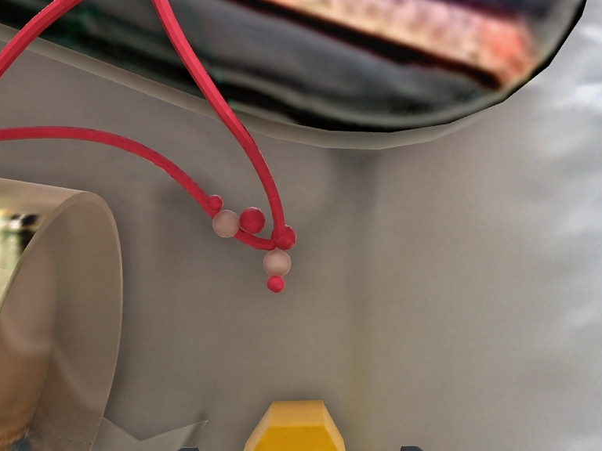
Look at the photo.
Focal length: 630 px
> How far is the surface at (24, 363) from me, looking through this camera?
A: 275 mm B: 129 mm
B
> Please identify which of the surface at (468, 4) and the surface at (273, 442) is nearest the camera.
A: the surface at (468, 4) B: the surface at (273, 442)
A
> How far does the camera sit from the surface at (274, 23)?
A: 320 mm B: 50 mm C: 173 mm D: 93 mm
D
> What distance is the surface at (230, 221) from the camera at?
A: 110 mm B: 56 mm
A
> Which has the lower depth value, the surface at (123, 4) or the surface at (32, 341)?
A: the surface at (32, 341) B: the surface at (123, 4)
B
